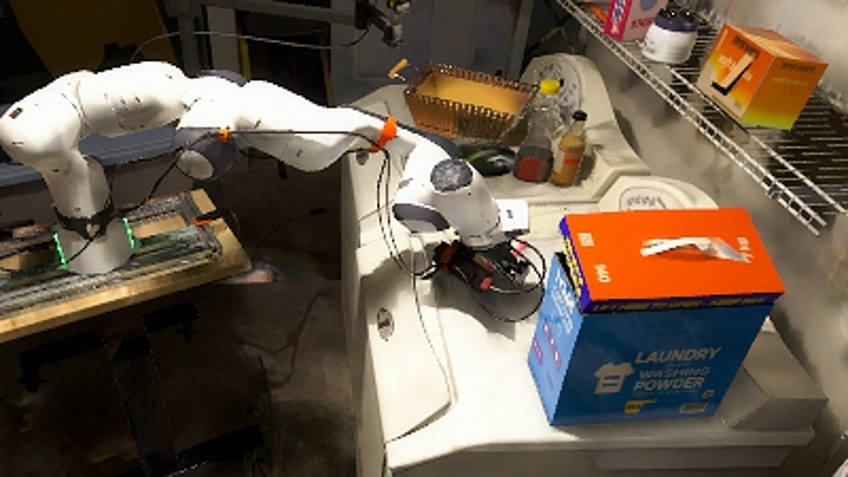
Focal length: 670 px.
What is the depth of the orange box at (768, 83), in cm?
123.5
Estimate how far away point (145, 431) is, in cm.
175.4
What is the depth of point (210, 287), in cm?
272.3
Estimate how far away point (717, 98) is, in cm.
124.9
